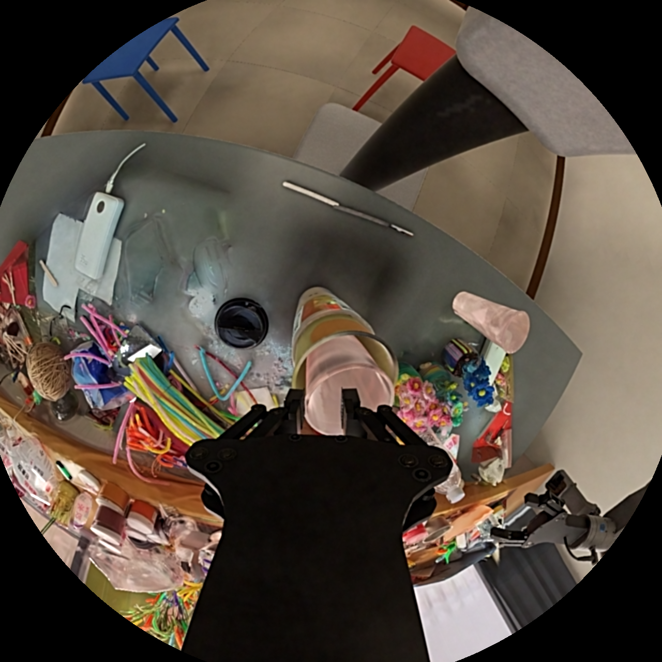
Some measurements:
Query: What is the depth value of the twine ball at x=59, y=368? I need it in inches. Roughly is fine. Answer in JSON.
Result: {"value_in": 11}
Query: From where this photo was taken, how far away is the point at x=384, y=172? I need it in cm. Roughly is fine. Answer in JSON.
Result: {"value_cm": 45}
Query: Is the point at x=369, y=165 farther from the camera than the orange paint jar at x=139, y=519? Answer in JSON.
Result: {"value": true}
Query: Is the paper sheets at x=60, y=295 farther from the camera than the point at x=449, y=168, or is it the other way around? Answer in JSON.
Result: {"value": "point at x=449, y=168"}
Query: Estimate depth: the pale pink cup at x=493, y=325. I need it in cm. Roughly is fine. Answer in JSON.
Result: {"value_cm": 32}
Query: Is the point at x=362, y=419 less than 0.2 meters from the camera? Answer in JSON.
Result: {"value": true}
